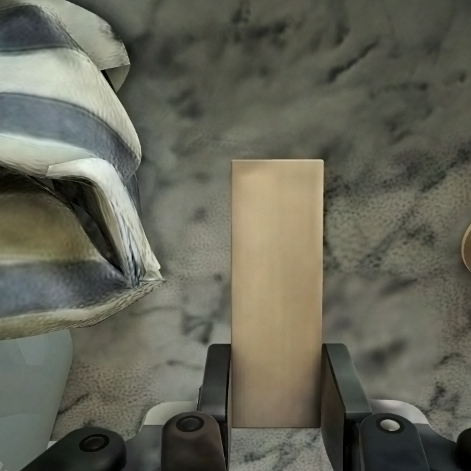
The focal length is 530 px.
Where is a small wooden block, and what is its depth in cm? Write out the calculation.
Pixel: (270, 342)
Edge pixels: (277, 159), (277, 427)
Apparent size = 427 - 159 = 268 px
True size ~ 7.5 cm
Distance = focal length * true size / apparent size = 530 * 7.5 / 268 = 14.8 cm
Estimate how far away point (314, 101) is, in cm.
26.8
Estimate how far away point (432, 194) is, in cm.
28.8
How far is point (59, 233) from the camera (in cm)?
22.2
